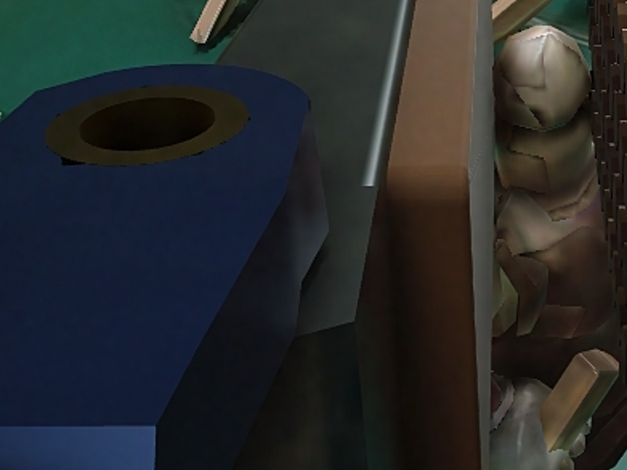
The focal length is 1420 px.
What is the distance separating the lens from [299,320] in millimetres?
41

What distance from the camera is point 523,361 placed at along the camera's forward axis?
0.376 feet

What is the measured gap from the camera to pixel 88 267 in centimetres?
3.6

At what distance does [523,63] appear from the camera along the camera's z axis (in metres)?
0.095

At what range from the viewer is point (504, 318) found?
0.346ft

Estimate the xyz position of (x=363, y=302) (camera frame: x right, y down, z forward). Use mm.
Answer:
(2, 2, 43)

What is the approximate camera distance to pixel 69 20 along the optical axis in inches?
12.11

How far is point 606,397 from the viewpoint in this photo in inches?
4.68

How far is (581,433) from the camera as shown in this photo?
0.114 metres

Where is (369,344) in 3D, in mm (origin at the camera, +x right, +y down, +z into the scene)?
(2, 3, 45)

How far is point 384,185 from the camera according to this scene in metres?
0.051

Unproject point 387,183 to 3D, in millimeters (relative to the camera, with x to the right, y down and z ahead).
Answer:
(3, -2, 52)
